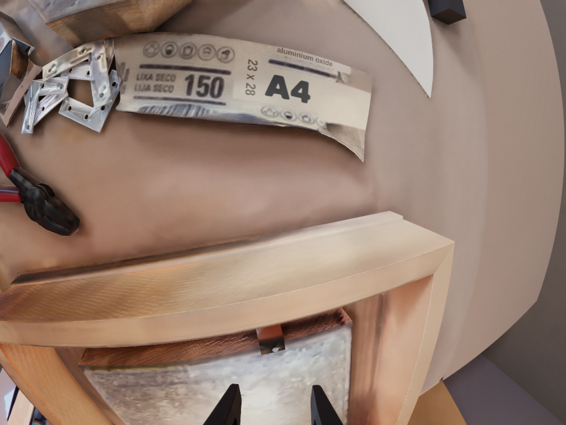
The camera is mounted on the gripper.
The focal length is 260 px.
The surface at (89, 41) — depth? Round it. 0.11 metres.
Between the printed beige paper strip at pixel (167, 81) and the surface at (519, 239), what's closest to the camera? The printed beige paper strip at pixel (167, 81).
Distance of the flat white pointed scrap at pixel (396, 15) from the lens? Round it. 0.15 metres.
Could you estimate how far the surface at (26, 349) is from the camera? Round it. 0.10 metres.
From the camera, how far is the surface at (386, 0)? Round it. 0.14 metres.
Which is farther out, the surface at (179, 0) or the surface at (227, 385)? The surface at (227, 385).
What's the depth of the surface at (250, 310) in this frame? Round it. 0.10 metres.
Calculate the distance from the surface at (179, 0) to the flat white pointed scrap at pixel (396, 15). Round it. 0.16 metres.
